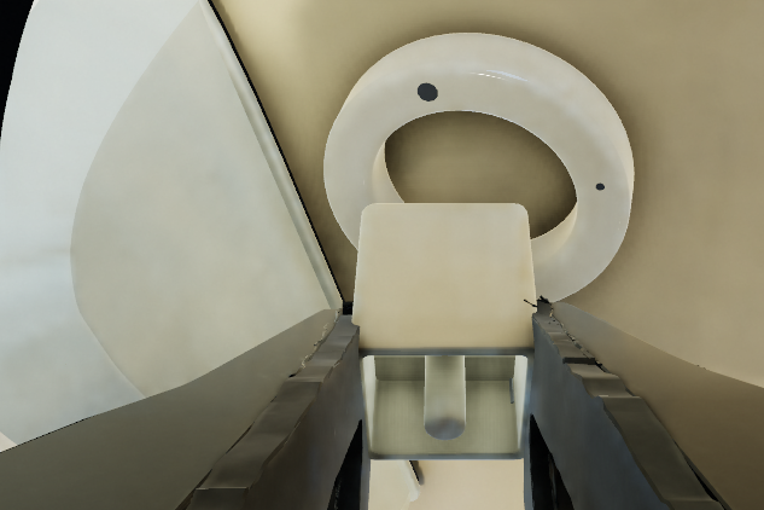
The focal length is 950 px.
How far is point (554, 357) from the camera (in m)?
0.076
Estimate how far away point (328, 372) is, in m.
0.070
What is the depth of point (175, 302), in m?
0.111
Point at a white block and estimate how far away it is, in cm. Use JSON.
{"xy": [414, 307], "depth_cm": 9.4}
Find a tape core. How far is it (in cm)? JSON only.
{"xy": [396, 90], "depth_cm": 10.9}
